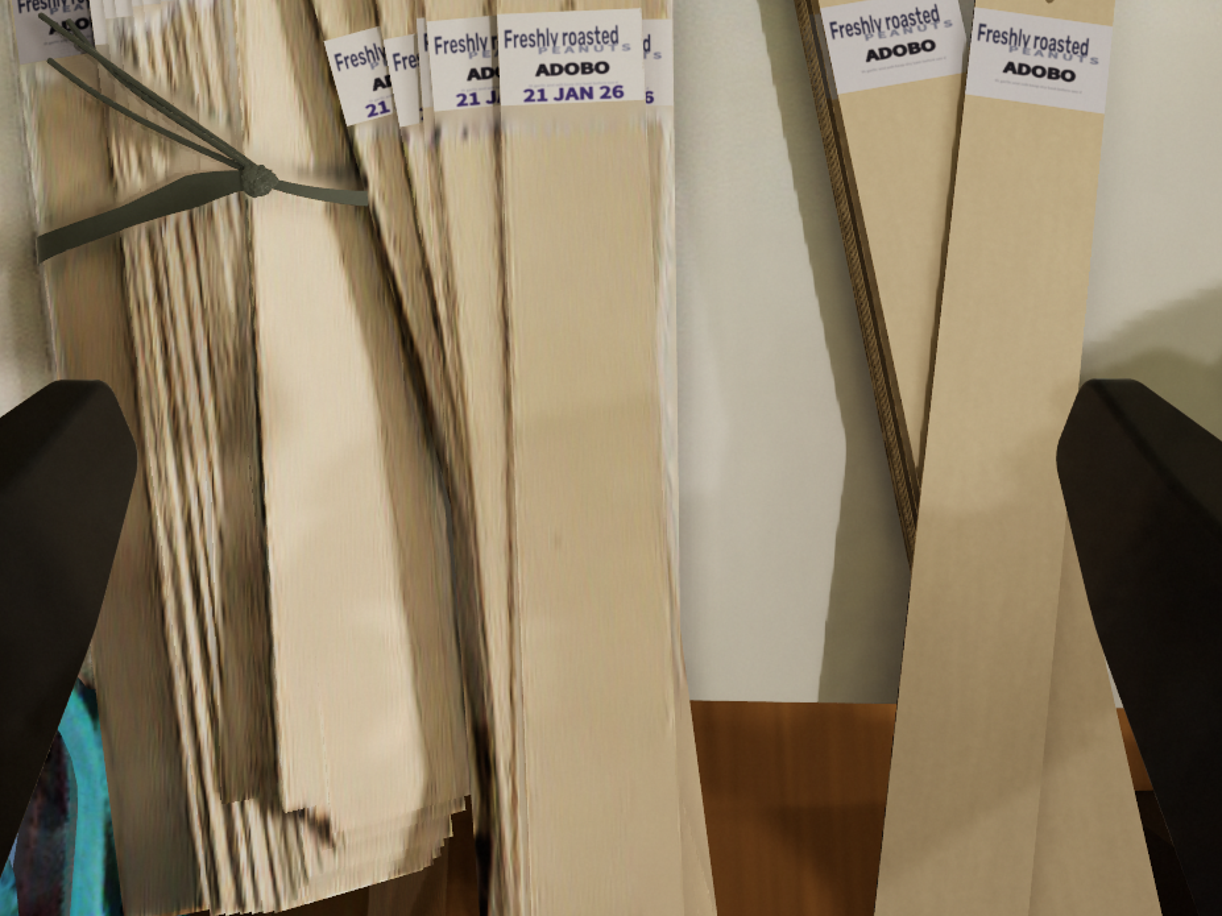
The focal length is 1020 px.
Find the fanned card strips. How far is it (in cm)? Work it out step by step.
Location: (604, 331)
Edges: (514, 440), (661, 434)
Span in the image = sqrt((661 - 514)^2 + (440 - 434)^2) = 147 px
True span: about 4.6 cm
Depth = focal length * true span / span in the image = 1020 * 4.6 / 147 = 31.9 cm
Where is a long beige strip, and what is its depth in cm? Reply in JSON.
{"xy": [1020, 284], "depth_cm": 32.6}
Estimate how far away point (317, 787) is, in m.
0.31
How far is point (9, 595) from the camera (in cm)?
7.4
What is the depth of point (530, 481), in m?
0.32
